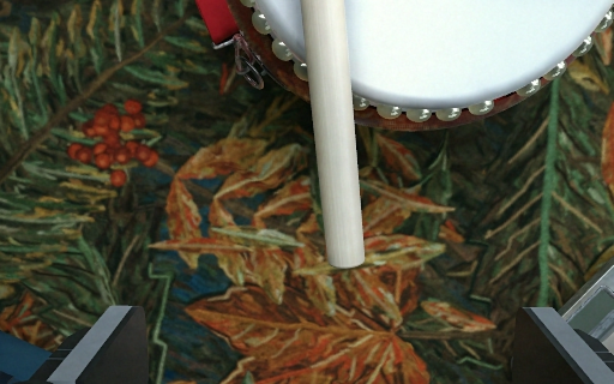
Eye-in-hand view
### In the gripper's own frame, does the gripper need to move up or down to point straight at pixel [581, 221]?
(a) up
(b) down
b

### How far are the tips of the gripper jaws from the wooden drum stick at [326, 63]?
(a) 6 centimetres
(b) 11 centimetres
b

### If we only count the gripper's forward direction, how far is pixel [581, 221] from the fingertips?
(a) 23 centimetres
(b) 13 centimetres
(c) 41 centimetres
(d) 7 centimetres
a

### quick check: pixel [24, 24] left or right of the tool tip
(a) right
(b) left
b

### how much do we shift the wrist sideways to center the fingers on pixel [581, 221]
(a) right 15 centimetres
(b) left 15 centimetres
a

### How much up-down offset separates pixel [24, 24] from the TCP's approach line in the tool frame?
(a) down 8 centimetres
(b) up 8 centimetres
b

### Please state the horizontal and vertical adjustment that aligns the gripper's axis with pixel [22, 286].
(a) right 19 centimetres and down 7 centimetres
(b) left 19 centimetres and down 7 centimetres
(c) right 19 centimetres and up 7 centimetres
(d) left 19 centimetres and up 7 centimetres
b

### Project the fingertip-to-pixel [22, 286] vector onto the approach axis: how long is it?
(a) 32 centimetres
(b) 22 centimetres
b

